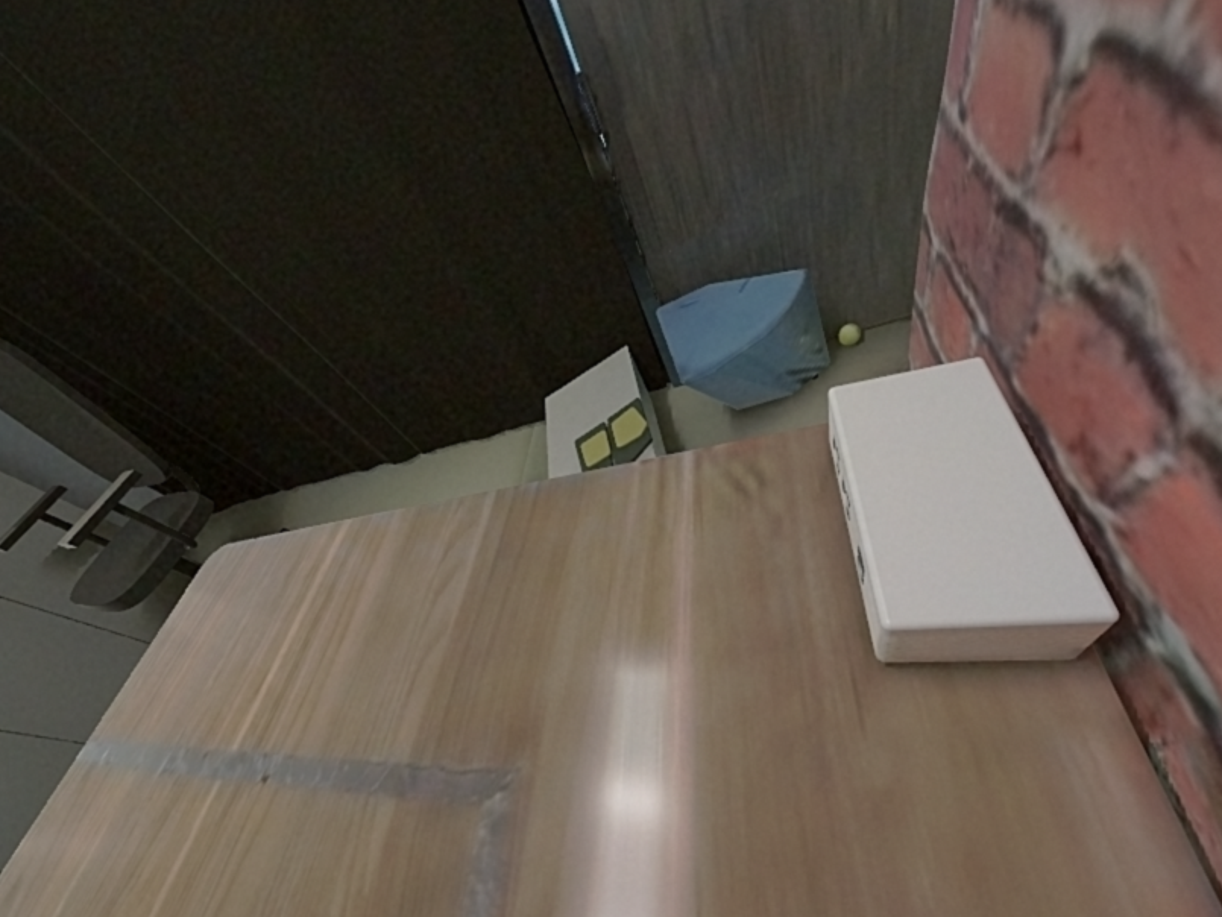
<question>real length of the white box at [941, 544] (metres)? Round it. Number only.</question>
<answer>0.14</answer>
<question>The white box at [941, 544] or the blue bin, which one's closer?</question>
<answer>white box</answer>
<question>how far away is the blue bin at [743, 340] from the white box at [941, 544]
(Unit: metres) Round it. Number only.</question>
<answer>1.11</answer>
